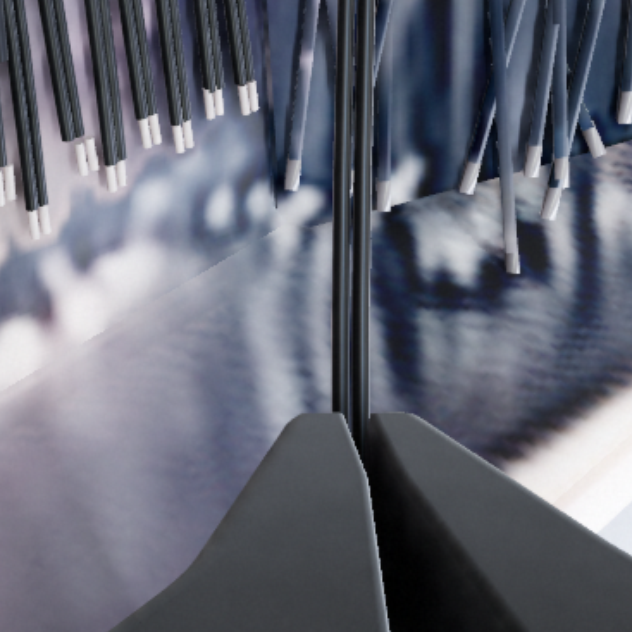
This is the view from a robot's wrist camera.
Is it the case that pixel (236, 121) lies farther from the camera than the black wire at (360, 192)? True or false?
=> True
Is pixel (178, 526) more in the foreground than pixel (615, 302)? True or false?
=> True
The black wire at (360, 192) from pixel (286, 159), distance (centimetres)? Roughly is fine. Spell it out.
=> Eight centimetres
